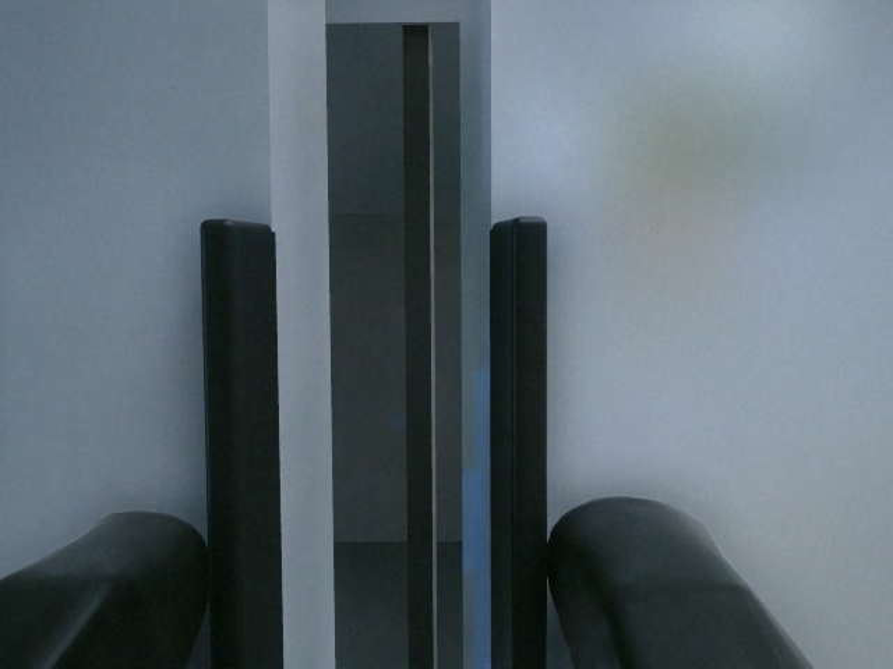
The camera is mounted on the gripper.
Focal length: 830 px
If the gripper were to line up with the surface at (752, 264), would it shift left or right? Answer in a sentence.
Relative to my fingers, the surface at (752, 264) is on my right.
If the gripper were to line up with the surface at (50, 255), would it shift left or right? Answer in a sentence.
Relative to my fingers, the surface at (50, 255) is on my left.
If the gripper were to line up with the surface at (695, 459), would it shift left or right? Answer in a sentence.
Relative to my fingers, the surface at (695, 459) is on my right.
